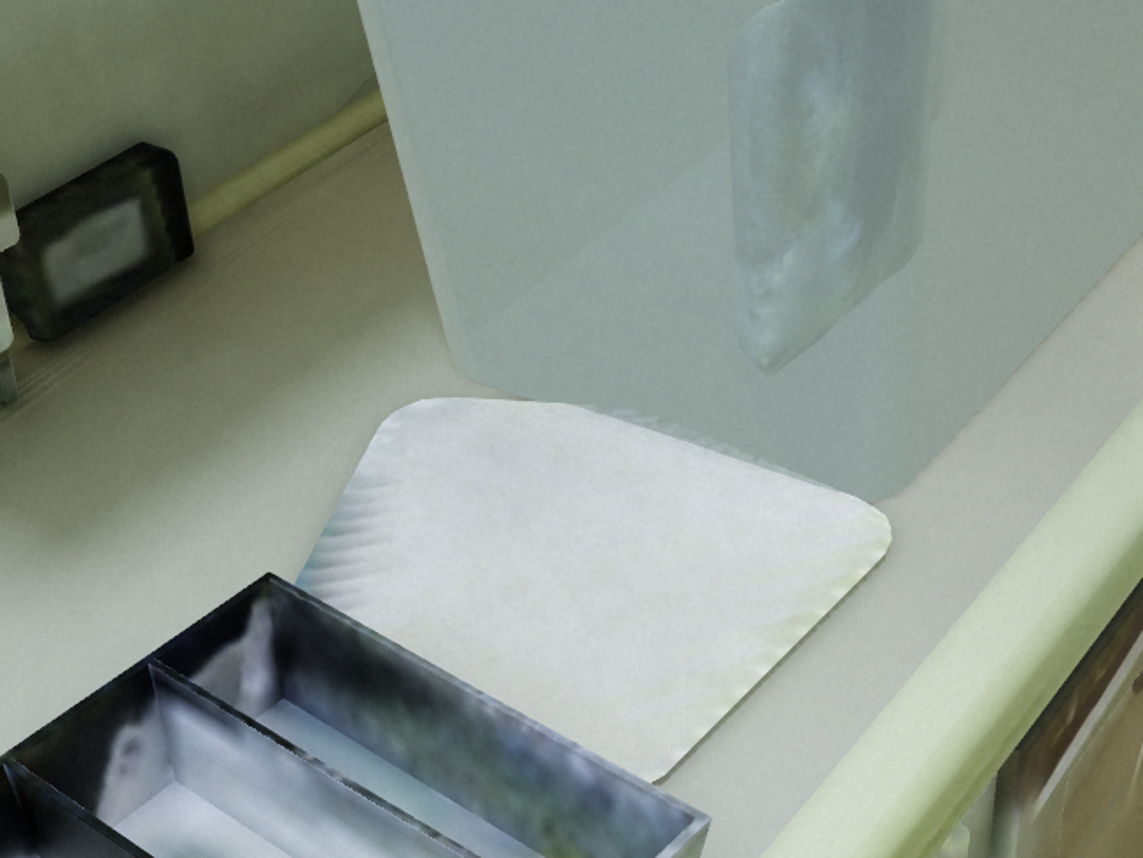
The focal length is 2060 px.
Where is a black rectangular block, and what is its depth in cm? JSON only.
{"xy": [140, 221], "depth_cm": 102.8}
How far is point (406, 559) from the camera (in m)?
0.833
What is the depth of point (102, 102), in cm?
101.4
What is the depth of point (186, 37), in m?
1.048
